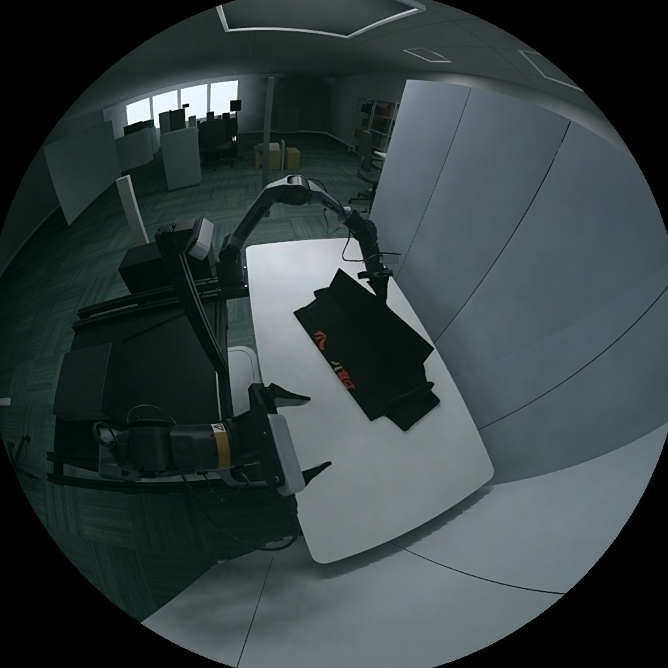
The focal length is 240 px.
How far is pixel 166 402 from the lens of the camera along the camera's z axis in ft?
1.77

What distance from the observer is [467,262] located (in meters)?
0.68

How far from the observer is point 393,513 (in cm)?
48.1

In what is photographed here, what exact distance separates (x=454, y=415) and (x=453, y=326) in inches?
12.54

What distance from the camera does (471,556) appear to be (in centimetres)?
26.6

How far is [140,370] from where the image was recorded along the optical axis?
573mm

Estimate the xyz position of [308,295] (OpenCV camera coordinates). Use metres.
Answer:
(-0.095, -0.143, 0.871)

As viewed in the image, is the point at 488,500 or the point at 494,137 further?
the point at 488,500

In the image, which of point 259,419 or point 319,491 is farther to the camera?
point 319,491

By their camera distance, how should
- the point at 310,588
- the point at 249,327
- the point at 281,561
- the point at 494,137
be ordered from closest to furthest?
the point at 310,588
the point at 494,137
the point at 281,561
the point at 249,327

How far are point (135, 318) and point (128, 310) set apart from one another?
4.6 centimetres

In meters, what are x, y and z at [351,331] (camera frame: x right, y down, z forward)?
(0.059, -0.007, 0.784)

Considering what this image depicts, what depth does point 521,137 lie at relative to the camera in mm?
334

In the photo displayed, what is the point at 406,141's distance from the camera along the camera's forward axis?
0.76 metres

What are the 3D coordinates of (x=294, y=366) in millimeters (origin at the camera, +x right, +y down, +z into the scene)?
(-116, 95, 695)

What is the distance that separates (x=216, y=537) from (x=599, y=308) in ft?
5.73

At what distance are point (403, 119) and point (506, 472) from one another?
4.772 ft

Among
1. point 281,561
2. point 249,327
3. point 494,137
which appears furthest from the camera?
point 249,327

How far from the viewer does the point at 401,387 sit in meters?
0.69

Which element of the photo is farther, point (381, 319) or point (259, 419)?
point (381, 319)

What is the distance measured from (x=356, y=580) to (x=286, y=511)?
806 mm

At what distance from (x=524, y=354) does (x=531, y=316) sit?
0.11 meters

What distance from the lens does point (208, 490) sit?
42.1cm
